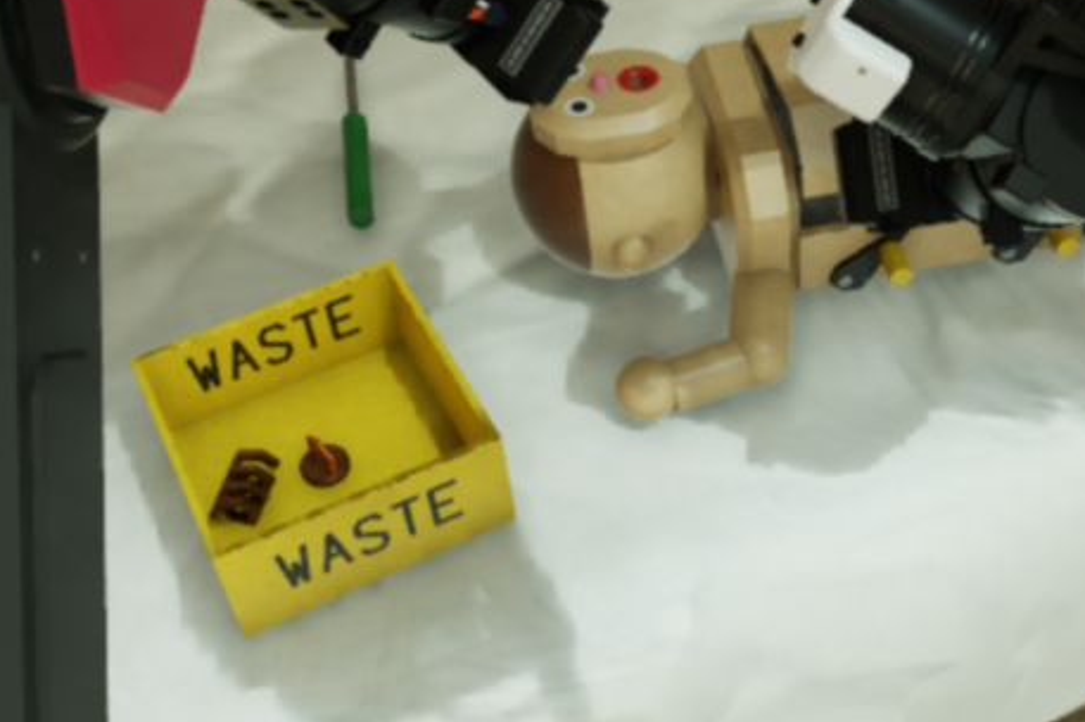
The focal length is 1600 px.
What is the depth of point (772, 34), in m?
0.79
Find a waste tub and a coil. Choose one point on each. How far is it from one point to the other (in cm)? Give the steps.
Waste tub: at (404, 502), depth ≈ 66.8 cm
Coil: at (229, 490), depth ≈ 70.3 cm
Offset in the image plane ≈ 8.1 cm
Depth offset = 70.3 - 66.8 = 3.5 cm
Total distance = √(offset in the image plane² + depth offset²) = √(8.1² + 3.5²) = 8.8 cm
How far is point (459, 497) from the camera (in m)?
0.68
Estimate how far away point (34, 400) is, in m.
0.29
